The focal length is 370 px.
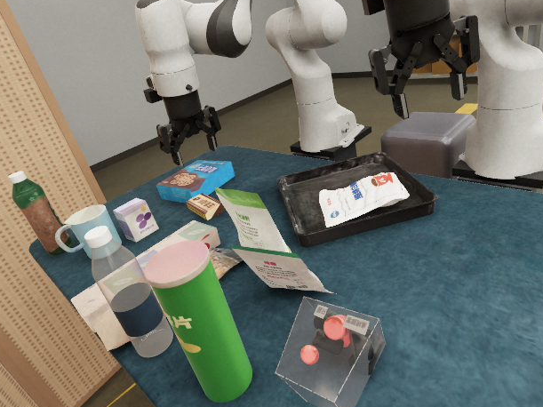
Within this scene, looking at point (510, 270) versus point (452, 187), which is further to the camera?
point (452, 187)

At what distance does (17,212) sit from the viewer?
1135 mm

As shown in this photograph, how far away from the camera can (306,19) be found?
0.89 metres

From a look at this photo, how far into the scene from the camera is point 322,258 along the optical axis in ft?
2.19

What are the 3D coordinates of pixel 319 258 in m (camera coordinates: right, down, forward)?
(0.088, 0.100, 0.669)

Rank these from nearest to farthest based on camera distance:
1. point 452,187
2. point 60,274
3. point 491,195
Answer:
1. point 491,195
2. point 452,187
3. point 60,274

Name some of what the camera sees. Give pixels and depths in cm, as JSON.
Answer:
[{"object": "clear plastic bottle", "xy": [145, 323], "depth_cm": 52.3}, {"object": "green canister", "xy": [216, 354], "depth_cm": 42.5}, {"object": "white sugar bag", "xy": [334, 214], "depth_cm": 75.9}, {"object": "clear plastic box", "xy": [316, 351], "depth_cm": 41.1}, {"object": "drink bottle", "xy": [46, 216], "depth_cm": 86.1}]

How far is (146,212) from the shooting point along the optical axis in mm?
874

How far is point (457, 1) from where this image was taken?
26.00 inches

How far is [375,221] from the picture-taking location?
27.39 inches

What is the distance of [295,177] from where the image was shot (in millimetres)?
938

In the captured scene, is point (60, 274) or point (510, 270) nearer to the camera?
point (510, 270)

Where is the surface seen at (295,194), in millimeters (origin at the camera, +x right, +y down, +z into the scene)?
(59, -23, 895)

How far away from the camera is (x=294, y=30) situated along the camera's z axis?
933 millimetres

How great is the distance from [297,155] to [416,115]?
384 millimetres

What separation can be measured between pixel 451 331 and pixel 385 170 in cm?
49.0

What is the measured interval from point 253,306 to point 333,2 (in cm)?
73.6

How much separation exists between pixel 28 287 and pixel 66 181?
358mm
